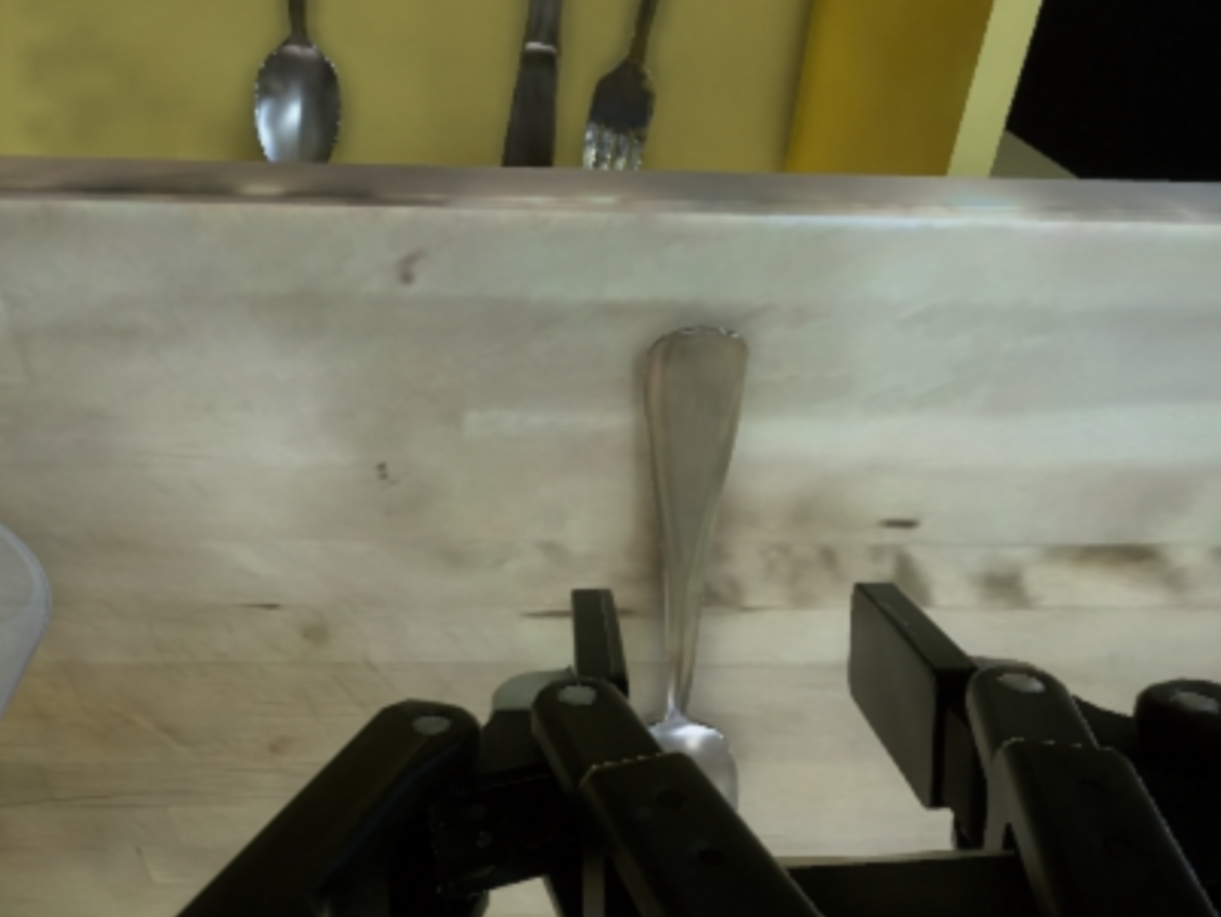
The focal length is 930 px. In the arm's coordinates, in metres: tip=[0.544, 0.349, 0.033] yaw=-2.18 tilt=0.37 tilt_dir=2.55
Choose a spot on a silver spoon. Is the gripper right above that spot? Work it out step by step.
Silver spoon: at (703, 399)
Where the gripper would land: (677, 419)
Gap right in the image: about 0.006 m
Gap up in the image: about 0.005 m
Image right, in the arm's axes = (cos(yaw), sin(yaw)) = (cos(-2.18), sin(-2.18)) = (-0.572, -0.820)
Image up, in the arm's axes = (-sin(yaw), cos(yaw)) = (0.820, -0.572)
Move = gap right * image right + gap up * image up = 0.006 * (-0.572, -0.820) + 0.005 * (0.820, -0.572) = (0.001, -0.008) m
Target = tip + move = (0.544, 0.349) + (0.001, -0.008) = (0.545, 0.341) m
Length of the move = sqrt(0.001^2 + (-0.008)^2) = 0.008 m
Lined up (within 0.02 m)? 0.008 < 0.02, so yes
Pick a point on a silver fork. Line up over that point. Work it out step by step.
Silver fork: at (630, 92)
Where the gripper would land: (677, 419)
Gap right in the image: about 0.008 m (measured parallel to the ground, though from here the point appears left of the landing spot)
Gap up in the image: about 0.019 m
Image right, in the arm's axes = (cos(yaw), sin(yaw)) = (cos(-2.18), sin(-2.18)) = (-0.572, -0.820)
Image up, in the arm's axes = (-sin(yaw), cos(yaw)) = (0.820, -0.572)
Move = gap right * image right + gap up * image up = 0.008 * (-0.572, -0.820) + 0.019 * (0.820, -0.572) = (0.011, -0.017) m
Target = tip + move = (0.544, 0.349) + (0.011, -0.017) = (0.555, 0.332) m
Length of the move = sqrt(0.011^2 + (-0.017)^2) = 0.02025 m
Lined up before moving (within 0.02 m)? 0.02025 >= 0.02, so no
